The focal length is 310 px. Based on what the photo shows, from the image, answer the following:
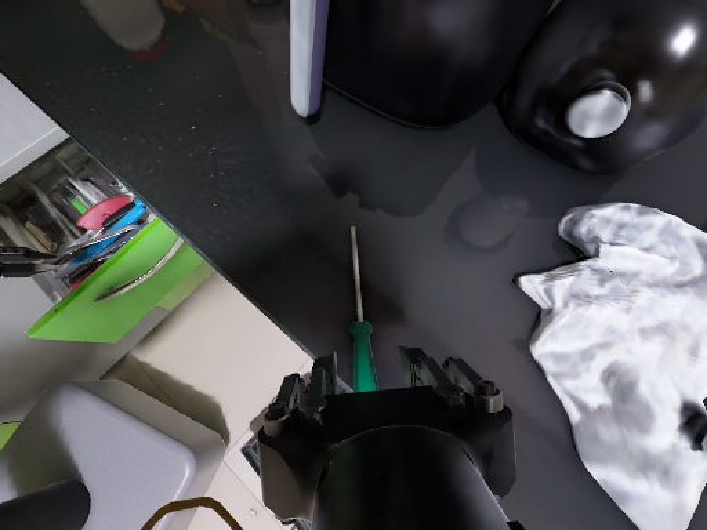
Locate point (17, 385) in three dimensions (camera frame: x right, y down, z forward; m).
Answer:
(-0.872, 0.313, 0.799)

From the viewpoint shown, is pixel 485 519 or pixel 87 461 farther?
pixel 87 461

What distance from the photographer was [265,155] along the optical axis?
350mm

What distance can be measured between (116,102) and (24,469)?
0.943m

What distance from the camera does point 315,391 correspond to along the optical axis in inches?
4.99

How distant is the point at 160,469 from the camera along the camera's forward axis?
2.459 feet

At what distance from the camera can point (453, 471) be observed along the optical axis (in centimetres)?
7.0

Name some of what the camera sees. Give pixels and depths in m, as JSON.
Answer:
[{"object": "green drawer", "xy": [126, 272], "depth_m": 0.509}, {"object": "green handled screwdriver", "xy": [363, 384], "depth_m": 0.248}, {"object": "blue utensil", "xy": [90, 254], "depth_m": 0.569}]

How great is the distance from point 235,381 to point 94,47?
3.116ft

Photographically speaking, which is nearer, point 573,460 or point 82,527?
point 573,460

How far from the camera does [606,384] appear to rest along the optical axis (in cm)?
24.7

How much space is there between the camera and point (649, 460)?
0.233 meters

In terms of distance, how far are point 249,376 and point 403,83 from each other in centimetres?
103.3

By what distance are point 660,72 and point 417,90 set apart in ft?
0.614

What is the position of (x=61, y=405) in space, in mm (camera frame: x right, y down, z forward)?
(-758, 364, 799)

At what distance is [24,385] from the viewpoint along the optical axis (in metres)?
0.816

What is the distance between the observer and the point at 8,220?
1.996 feet

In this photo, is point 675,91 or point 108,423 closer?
point 675,91
